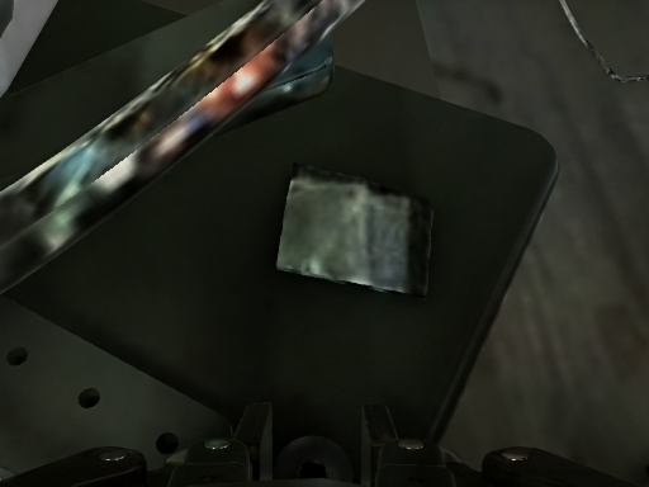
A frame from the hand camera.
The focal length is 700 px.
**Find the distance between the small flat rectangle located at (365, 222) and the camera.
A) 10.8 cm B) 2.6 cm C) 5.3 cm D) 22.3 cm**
D

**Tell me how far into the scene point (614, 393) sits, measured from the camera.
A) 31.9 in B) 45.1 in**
B

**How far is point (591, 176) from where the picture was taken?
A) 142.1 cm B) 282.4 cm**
A

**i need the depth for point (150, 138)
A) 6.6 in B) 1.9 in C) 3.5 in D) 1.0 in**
C

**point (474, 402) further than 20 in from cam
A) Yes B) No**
A

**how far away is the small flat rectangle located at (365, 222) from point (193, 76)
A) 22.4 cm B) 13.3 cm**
B

